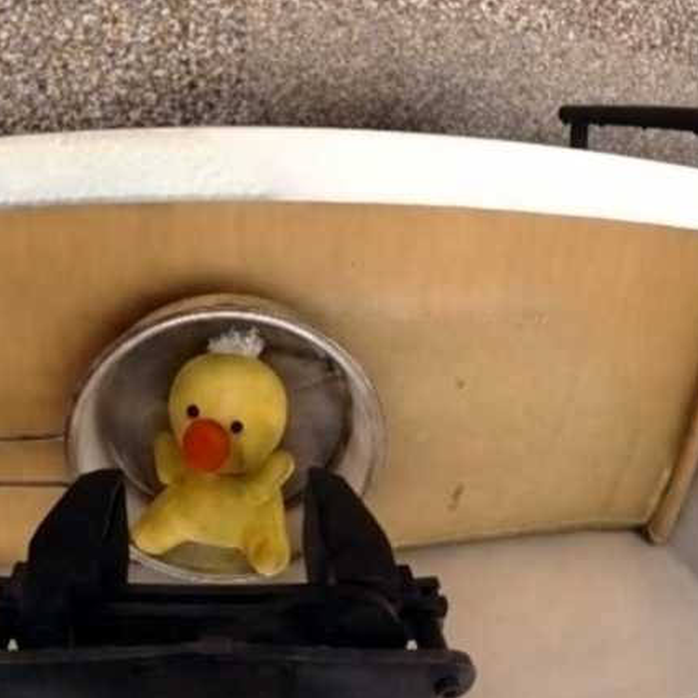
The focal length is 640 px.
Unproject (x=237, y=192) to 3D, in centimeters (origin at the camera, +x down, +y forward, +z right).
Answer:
(-2.8, 11.0, -1.9)

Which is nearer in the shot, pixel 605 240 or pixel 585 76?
pixel 605 240

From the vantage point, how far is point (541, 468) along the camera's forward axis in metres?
0.251

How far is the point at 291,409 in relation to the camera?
21.4 centimetres

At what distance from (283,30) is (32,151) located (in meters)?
0.536

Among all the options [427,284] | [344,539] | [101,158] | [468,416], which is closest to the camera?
[101,158]

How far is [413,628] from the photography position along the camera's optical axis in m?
0.125

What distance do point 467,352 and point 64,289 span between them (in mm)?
135

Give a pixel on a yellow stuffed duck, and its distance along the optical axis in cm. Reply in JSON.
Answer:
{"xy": [237, 408], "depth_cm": 17.8}

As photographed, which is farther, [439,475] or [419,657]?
[439,475]

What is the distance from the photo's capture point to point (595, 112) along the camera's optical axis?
0.387m

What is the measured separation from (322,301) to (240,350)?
0.031 meters

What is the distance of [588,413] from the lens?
24.4cm

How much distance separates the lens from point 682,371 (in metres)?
0.241

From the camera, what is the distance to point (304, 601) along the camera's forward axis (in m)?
0.108

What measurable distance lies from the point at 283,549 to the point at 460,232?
0.114 meters

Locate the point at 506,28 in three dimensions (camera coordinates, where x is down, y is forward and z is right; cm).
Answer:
(-32.7, 59.9, 17.6)

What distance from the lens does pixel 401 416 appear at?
22.5 centimetres
